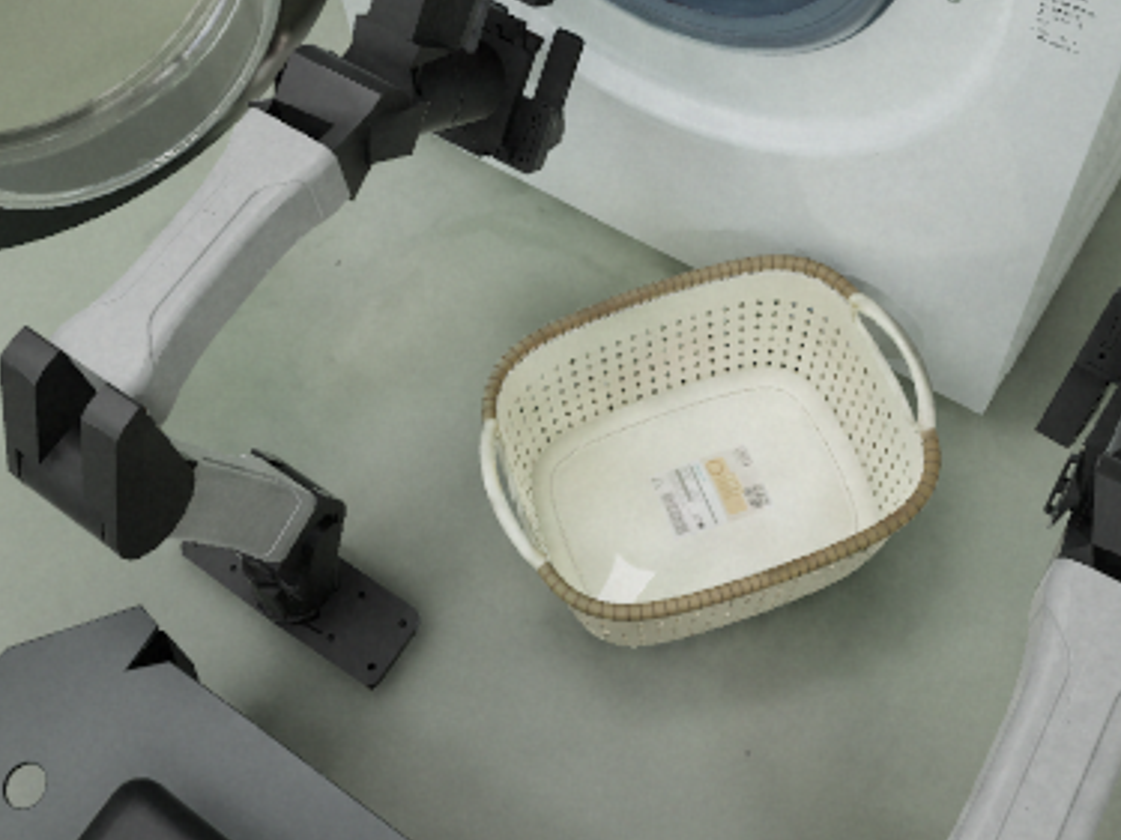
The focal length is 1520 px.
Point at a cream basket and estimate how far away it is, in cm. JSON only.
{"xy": [626, 491], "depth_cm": 120.6}
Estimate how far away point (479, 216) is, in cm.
137.1
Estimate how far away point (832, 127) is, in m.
1.03
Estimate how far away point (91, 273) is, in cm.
139.7
